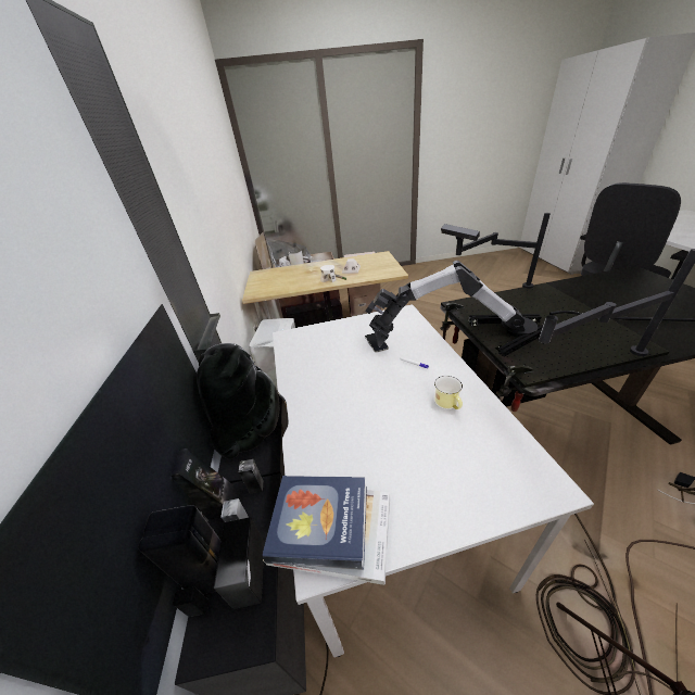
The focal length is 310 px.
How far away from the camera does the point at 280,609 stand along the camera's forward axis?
94.1 centimetres

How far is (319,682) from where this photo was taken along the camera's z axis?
110.8cm

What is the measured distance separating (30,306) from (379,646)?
1.510 metres

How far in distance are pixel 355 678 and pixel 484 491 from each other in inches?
34.58

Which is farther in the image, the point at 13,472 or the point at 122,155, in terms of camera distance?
the point at 122,155

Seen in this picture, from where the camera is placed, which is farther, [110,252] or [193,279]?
[193,279]

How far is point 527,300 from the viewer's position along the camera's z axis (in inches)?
61.28

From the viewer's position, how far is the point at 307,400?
4.051ft

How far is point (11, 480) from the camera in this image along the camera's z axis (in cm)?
49.9

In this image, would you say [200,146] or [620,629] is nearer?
[620,629]

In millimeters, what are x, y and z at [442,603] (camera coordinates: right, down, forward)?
(382, 1028, 1255)

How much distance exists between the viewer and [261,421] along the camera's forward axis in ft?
4.115

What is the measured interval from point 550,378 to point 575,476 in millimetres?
889

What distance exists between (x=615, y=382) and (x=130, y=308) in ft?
9.015

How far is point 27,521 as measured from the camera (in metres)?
0.508

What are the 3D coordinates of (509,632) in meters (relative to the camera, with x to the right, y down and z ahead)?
(0.607, 1.065, 1.167)

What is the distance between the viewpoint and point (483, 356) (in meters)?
1.448
